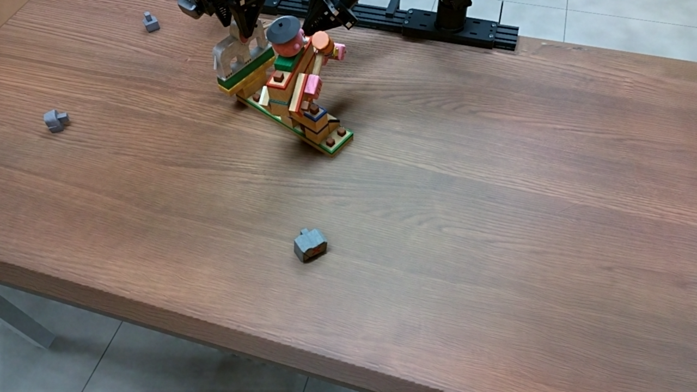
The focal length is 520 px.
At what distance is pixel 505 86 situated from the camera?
1.047 meters

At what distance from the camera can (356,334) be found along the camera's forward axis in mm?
756

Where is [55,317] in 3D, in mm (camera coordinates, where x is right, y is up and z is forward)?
(-900, -374, 1584)

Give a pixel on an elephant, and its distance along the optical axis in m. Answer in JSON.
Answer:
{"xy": [222, 57], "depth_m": 0.923}

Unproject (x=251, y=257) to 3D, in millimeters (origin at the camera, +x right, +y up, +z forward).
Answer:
(-158, -100, 837)

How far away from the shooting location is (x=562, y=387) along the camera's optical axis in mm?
702

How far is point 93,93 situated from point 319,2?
0.516 metres

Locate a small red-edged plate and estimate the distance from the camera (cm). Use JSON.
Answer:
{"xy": [299, 97], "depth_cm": 81.7}

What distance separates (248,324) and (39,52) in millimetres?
848

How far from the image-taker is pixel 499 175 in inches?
36.10

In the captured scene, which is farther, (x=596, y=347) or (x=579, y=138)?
(x=579, y=138)

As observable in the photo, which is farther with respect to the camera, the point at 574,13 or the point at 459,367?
the point at 574,13

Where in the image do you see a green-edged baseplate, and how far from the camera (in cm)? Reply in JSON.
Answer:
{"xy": [335, 145], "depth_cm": 95.0}

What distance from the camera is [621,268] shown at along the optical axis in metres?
0.803

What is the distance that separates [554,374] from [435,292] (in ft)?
0.643

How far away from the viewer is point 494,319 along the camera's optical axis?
2.500ft

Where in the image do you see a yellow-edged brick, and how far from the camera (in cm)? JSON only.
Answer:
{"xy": [234, 88], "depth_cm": 98.3}

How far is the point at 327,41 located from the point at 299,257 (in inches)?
13.54

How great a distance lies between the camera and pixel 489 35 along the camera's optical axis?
1.099 meters

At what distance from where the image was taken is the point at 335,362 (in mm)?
733
